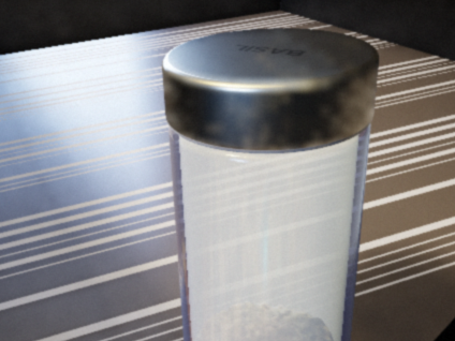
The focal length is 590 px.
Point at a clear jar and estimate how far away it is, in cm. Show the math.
Pixel: (236, 292)
Edges: (179, 277), (356, 275)
Size in pixels = √((356 − 179)² + (277 − 275)²) = 177 px
Real size ≈ 4.0 cm
Distance from the camera = focal length × real size / size in pixels = 590 × 4.0 / 177 = 13.3 cm
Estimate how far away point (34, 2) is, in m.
0.52
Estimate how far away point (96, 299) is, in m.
0.20
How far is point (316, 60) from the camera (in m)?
0.12
